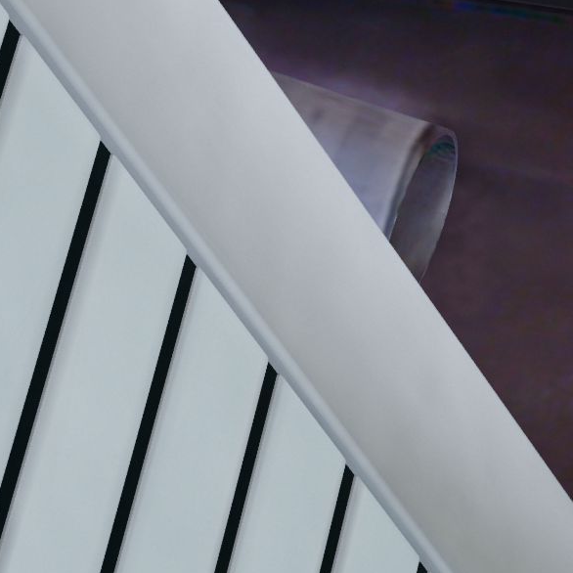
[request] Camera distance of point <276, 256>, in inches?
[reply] Around 33.9 inches.
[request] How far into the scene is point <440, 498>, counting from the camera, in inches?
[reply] Around 35.9 inches.
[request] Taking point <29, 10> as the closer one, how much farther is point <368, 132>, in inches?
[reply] Around 25.5 inches.
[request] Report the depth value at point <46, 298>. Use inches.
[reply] Around 31.3 inches.
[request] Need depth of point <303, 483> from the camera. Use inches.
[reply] Around 34.2 inches.
